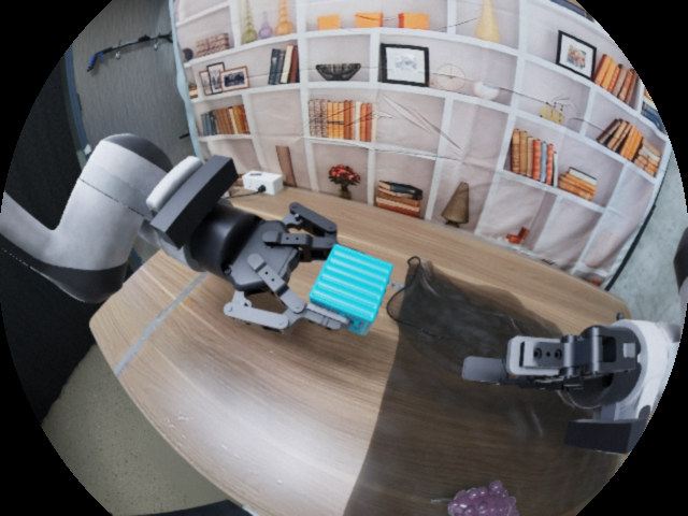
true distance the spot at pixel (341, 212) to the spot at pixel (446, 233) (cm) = 30
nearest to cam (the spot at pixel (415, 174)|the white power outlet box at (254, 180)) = spot at pixel (415, 174)
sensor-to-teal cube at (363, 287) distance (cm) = 19
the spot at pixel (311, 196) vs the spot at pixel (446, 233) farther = spot at pixel (311, 196)
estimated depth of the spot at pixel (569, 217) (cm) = 43
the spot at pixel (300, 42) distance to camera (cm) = 42
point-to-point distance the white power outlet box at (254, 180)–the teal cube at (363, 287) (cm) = 69
